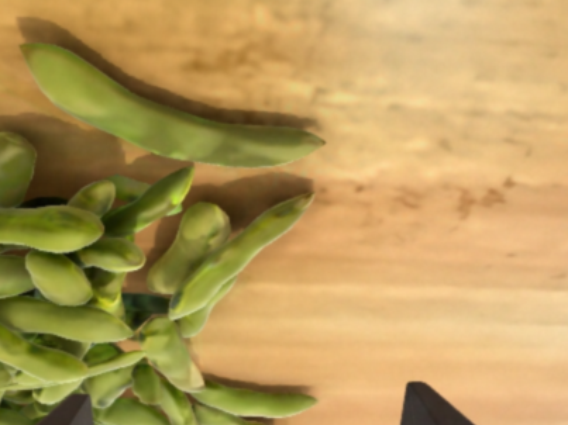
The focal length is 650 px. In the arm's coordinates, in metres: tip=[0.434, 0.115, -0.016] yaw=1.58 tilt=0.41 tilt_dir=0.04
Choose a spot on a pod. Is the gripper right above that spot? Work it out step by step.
Pod: pixel (282, 220)
Going straight down, the gripper lands at: (251, 113)
Error right in the image ≈ 0.010 m
Error up in the image ≈ -0.028 m
Image right, in the arm's axes = (cos(yaw), sin(yaw)) = (cos(1.58), sin(1.58)) = (-0.009, 1.000)
Image up, in the arm's axes = (-sin(yaw), cos(yaw)) = (-1.000, -0.009)
Move = error right × image right + error up × image up = 0.010 × (-0.009, 1.000) + (-0.028) × (-1.000, -0.009) = (0.028, 0.010) m
New position = tip + move = (0.434, 0.115) + (0.028, 0.010) = (0.462, 0.125) m
Length of the move = √(0.028² + 0.010²) = 0.030 m
Lined up (within 0.02 m)? 0.030 ≥ 0.02, so no
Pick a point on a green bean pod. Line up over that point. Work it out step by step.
Green bean pod: pixel (99, 93)
Going straight down, the gripper lands at: (251, 113)
Error right in the image ≈ -0.033 m
Error up in the image ≈ 0.012 m
Image right, in the arm's axes = (cos(yaw), sin(yaw)) = (cos(1.58), sin(1.58)) = (-0.009, 1.000)
Image up, in the arm's axes = (-sin(yaw), cos(yaw)) = (-1.000, -0.009)
Move = error right × image right + error up × image up = -0.033 × (-0.009, 1.000) + 0.012 × (-1.000, -0.009) = (-0.012, -0.033) m
New position = tip + move = (0.434, 0.115) + (-0.012, -0.033) = (0.422, 0.082) m
Length of the move = √((-0.012)² + (-0.033)²) = 0.035 m
Lined up before moving (within 0.02 m)? 0.035 ≥ 0.02, so no
